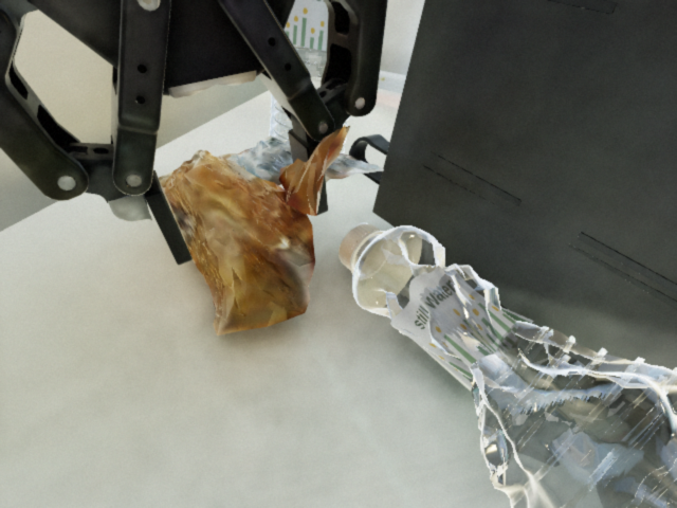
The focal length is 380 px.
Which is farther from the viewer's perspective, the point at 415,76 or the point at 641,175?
the point at 415,76

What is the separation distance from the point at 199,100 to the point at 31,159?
83.2cm

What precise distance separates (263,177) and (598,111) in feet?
0.519

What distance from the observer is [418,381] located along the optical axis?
0.556 feet

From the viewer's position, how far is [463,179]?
18.4 centimetres

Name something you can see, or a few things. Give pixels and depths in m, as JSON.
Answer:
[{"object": "crumpled snack bag", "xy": [220, 215], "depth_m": 0.197}]

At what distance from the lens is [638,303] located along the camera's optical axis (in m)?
0.145

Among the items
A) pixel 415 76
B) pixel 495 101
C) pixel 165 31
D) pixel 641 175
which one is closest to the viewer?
pixel 165 31

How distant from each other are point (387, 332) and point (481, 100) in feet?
0.382

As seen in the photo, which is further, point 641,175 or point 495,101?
point 495,101

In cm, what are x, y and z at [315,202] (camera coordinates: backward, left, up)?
(-14.8, 0.9, 2.0)

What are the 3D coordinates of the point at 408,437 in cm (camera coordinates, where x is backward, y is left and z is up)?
(-14.7, -2.7, -7.2)

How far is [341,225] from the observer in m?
0.265

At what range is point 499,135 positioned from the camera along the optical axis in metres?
0.165

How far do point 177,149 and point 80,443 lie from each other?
25.2 centimetres

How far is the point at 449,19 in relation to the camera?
0.167 m

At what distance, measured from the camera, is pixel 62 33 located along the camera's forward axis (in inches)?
26.29

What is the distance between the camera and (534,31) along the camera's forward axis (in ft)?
0.473
